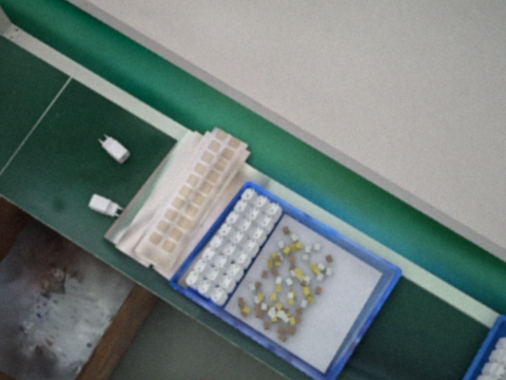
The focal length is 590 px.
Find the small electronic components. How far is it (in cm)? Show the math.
Pixel: (307, 296)
Endpoints: (254, 262), (353, 323)
Size in the image = √((353 - 254)² + (323 - 262)²) = 116 px
Real size ≈ 27.4 cm
Distance = focal length · real size / size in the image = 590 · 27.4 / 116 = 139.4 cm
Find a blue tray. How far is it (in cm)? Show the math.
Pixel: (369, 308)
Endpoints: (208, 229), (366, 329)
Size in the image = √((366 - 208)² + (329 - 229)²) = 187 px
Real size ≈ 44.1 cm
Distance = focal length · real size / size in the image = 590 · 44.1 / 187 = 139.1 cm
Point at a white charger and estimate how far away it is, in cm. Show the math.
Pixel: (100, 202)
Endpoints: (90, 200), (116, 210)
Size in the image = √((116 - 90)² + (210 - 200)²) = 28 px
Real size ≈ 6.7 cm
Distance = focal length · real size / size in the image = 590 · 6.7 / 28 = 141.2 cm
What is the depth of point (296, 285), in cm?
141.5
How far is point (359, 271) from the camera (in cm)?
142.4
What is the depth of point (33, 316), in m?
1.938
